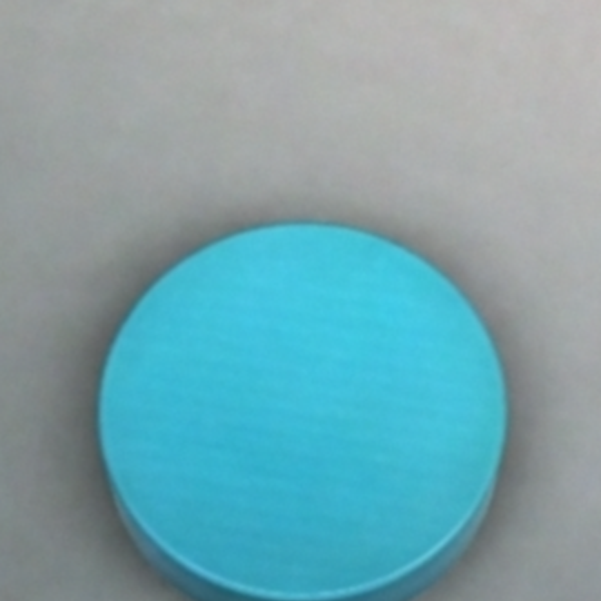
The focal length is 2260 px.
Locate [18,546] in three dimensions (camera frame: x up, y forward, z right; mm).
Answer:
(-32, 292, -36)

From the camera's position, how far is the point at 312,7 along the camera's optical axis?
0.324 metres

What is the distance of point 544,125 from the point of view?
31.6 centimetres

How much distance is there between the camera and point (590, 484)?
295mm

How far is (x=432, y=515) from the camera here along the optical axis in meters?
0.277

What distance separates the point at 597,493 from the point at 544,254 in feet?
0.114

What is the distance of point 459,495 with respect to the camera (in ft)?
0.913

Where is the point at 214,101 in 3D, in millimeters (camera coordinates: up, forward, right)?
(28, 318, -12)

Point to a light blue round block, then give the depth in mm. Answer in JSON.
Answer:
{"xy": [370, 459], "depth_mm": 280}

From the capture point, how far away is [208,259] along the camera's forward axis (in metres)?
0.291

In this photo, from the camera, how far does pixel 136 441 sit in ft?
0.922

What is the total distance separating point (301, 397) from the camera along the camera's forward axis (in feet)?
0.930
